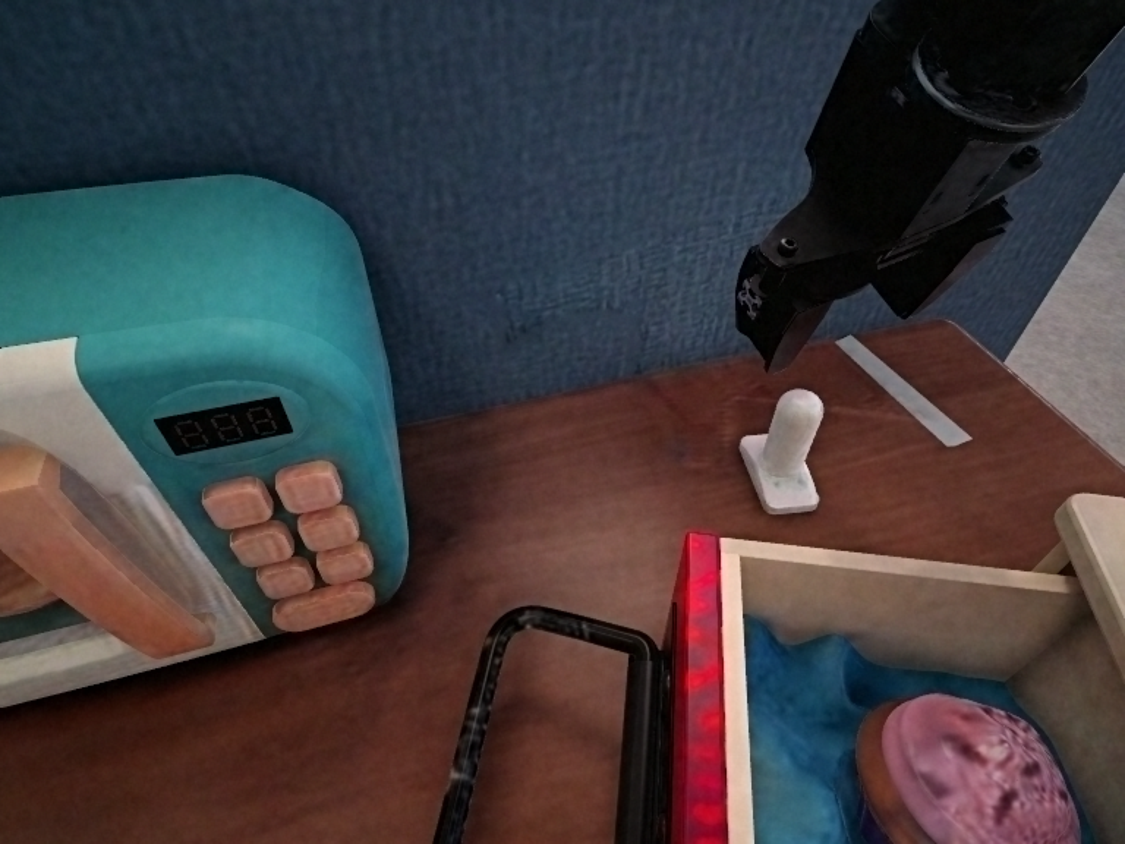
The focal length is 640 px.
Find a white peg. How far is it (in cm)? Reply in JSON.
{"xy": [791, 422], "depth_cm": 27.9}
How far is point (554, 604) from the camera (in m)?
0.271
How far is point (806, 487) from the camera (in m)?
0.302
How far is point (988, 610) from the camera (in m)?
0.190
